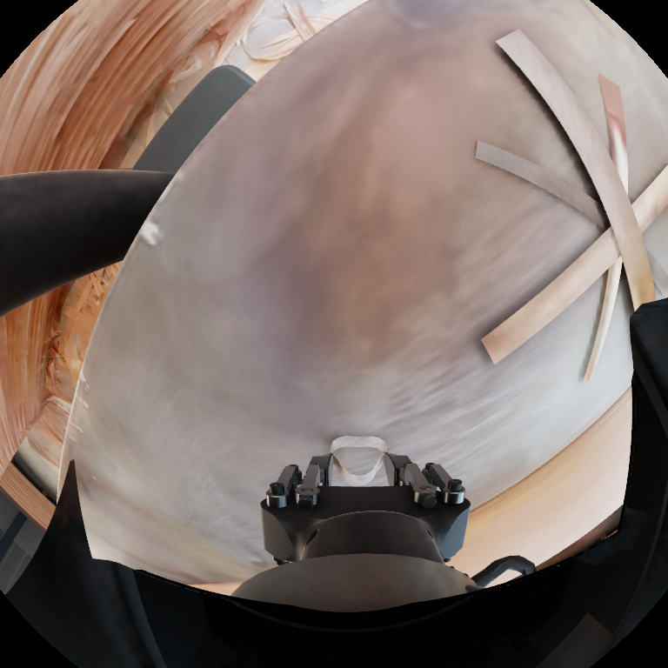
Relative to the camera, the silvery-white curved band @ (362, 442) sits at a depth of 23.1 cm.
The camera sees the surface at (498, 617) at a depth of 0.9 cm.
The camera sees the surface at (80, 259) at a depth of 20.6 cm.
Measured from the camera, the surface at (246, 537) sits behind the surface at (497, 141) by 20.9 cm.
